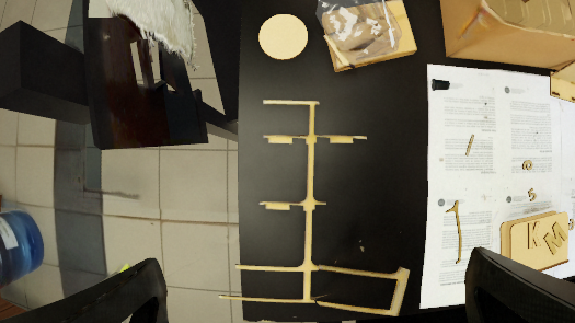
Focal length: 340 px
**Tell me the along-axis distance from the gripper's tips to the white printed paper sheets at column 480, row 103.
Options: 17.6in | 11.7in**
11.7in

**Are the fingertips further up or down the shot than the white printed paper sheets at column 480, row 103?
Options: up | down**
down

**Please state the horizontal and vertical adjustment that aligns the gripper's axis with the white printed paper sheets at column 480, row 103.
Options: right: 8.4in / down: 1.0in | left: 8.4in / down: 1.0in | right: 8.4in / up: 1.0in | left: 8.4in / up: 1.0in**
right: 8.4in / down: 1.0in

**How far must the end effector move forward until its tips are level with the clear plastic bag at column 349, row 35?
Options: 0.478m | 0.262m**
0.262m

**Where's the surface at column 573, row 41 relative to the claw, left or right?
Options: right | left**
right

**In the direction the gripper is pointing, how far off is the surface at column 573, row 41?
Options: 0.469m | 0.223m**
0.223m

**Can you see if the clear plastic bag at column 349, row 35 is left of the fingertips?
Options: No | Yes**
No

